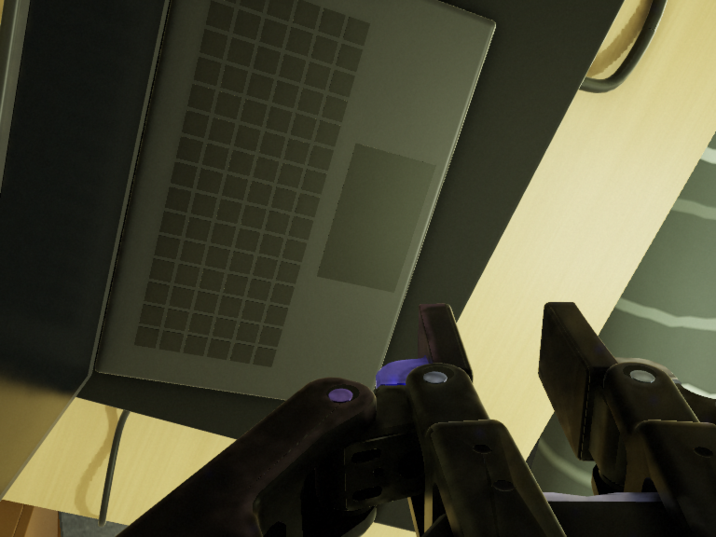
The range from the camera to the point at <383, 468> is 11.8 cm.
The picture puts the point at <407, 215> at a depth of 53.1 cm.
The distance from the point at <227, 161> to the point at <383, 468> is 39.7 cm.
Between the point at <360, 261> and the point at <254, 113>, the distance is 14.3 cm.
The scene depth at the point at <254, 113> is 47.7 cm.
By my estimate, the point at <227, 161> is 48.5 cm from the camera.
